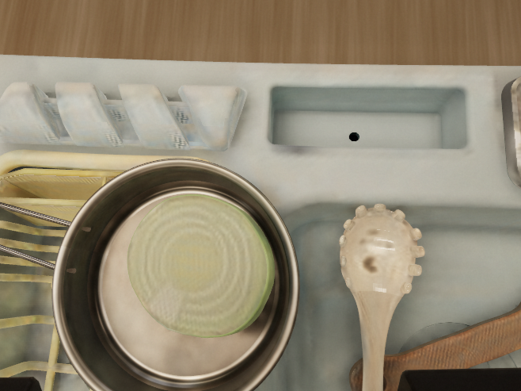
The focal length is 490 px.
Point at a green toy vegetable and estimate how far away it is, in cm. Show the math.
Location: (227, 287)
Edge pixels: (178, 333), (222, 200)
Size in pixels = sqrt((222 - 178)^2 + (333 - 200)^2) = 140 px
True size: about 5.2 cm
Depth = focal length * true size / size in pixels = 490 * 5.2 / 140 = 18.2 cm
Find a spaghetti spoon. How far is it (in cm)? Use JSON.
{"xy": [375, 239], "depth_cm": 24.3}
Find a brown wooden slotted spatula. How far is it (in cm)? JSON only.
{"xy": [481, 344], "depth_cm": 25.1}
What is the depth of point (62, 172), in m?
0.24
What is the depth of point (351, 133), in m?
0.28
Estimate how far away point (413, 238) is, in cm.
23.0
